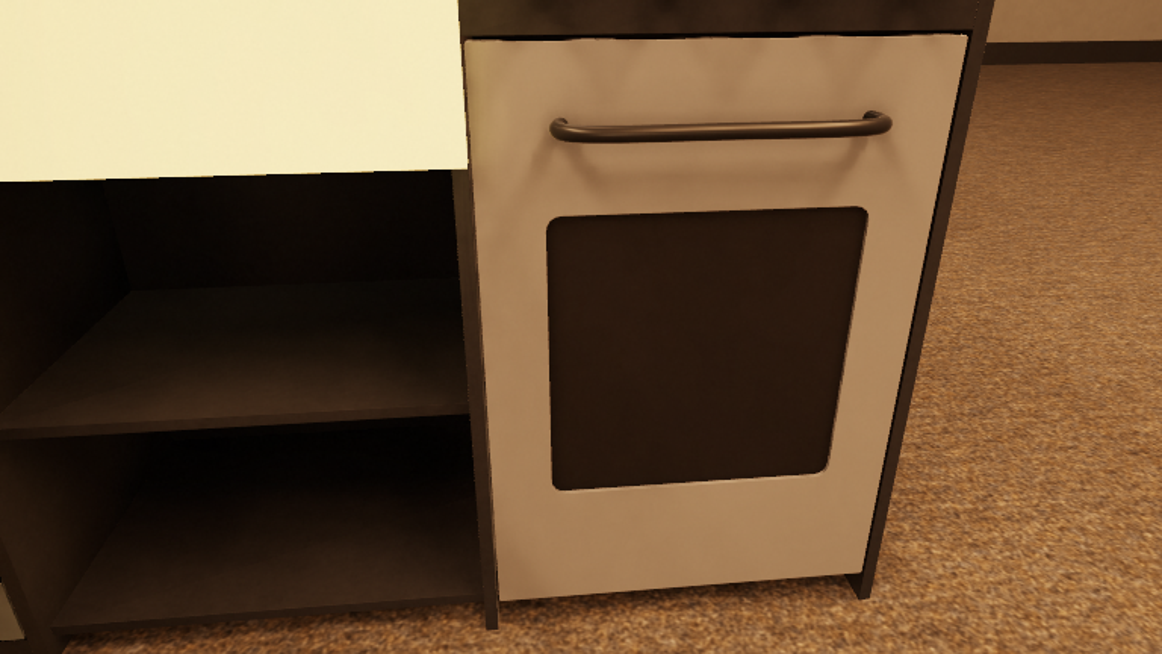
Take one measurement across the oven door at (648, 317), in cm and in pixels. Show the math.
Actual size ≈ 29.0 cm
Edge pixels: (481, 320), (912, 314)
Size in the image = √((912 - 481)² + (320 - 314)²) = 431 px
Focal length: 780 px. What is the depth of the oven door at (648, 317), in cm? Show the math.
Distance from the camera = focal length × actual size / size in the image = 780 × 29.0 / 431 = 52.5 cm
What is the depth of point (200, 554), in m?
0.649
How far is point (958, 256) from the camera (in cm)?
136.6
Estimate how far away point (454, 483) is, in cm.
73.5
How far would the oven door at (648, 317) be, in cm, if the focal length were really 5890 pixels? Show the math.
Distance from the camera = focal length × actual size / size in the image = 5890 × 29.0 / 431 = 396.3 cm
